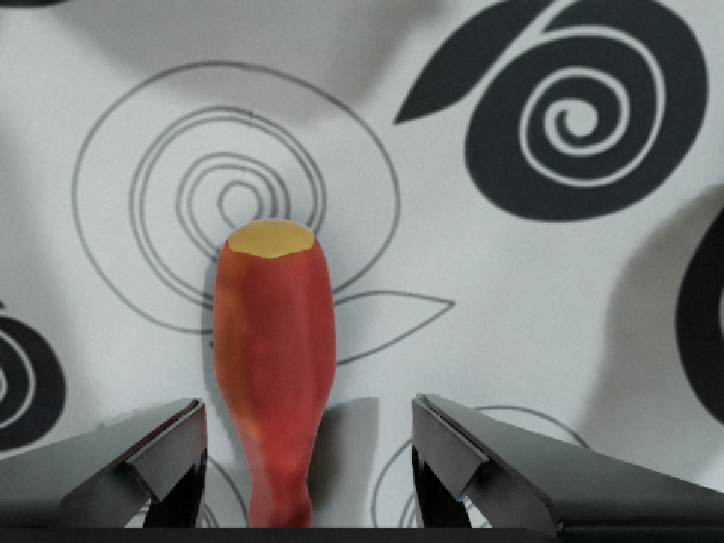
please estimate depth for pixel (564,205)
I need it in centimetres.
17.4 centimetres.

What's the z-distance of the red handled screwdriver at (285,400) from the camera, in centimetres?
15.7 centimetres.

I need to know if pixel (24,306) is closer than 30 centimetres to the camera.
Yep.

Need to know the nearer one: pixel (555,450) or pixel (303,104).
Pixel (555,450).

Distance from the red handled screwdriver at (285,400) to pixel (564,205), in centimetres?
7.5 centimetres.

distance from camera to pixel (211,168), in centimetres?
16.5 centimetres.

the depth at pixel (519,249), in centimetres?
17.6 centimetres.

